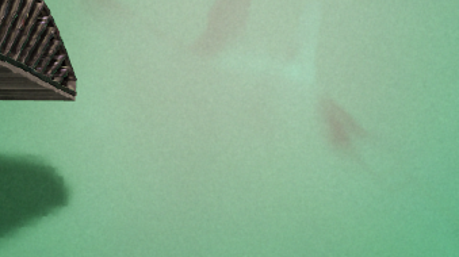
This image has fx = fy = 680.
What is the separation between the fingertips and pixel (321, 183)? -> Approximately 133 millimeters.
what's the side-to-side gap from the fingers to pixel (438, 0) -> 123 millimeters right.
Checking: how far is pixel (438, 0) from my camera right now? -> Approximately 312 millimeters.
